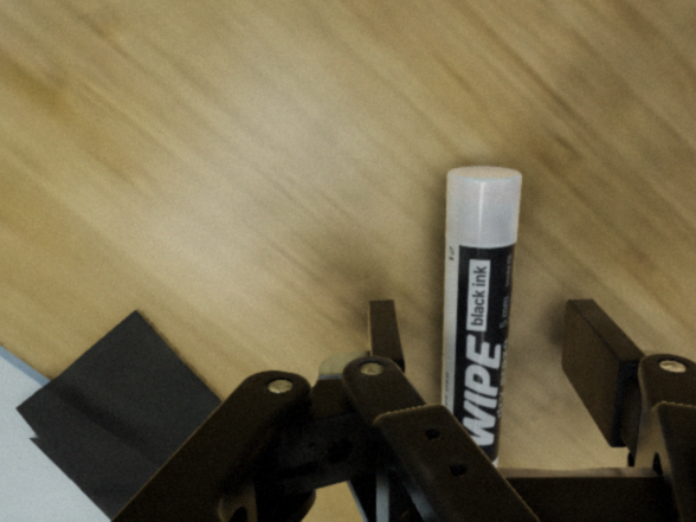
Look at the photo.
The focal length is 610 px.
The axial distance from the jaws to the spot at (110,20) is 0.5 centimeters.
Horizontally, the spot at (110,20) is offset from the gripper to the left.
